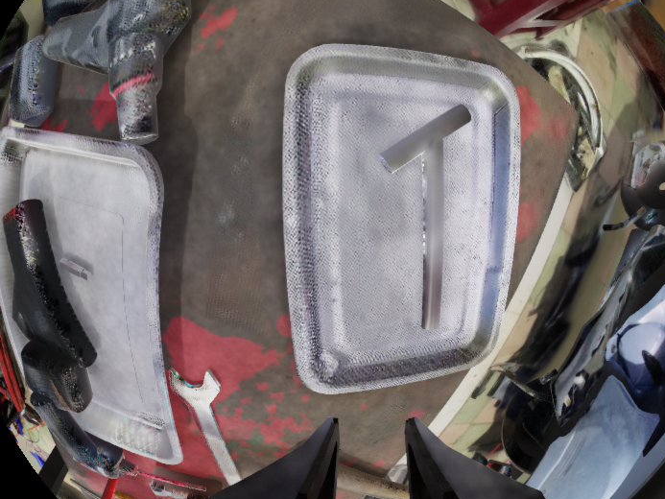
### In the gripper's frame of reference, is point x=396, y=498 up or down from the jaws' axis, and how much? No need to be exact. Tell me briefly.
You'd move 13 in down.

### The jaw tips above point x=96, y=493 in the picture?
Yes.

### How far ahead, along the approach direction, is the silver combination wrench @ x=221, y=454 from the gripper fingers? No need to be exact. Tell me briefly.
4 in forward.

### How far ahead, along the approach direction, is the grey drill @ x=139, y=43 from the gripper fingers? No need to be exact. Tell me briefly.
1 in forward.

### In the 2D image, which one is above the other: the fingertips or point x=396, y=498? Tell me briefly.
In the 2D image, the fingertips are above point x=396, y=498.

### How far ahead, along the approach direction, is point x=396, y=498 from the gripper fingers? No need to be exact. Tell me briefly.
6 in forward.

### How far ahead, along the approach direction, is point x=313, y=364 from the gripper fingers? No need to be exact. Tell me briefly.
4 in forward.

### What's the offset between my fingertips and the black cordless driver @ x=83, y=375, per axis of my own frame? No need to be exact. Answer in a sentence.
11 in left, 2 in down and 1 in forward to get there.

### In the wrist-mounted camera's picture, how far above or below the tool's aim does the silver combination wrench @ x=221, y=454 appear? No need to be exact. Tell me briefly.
Move 7 in down.

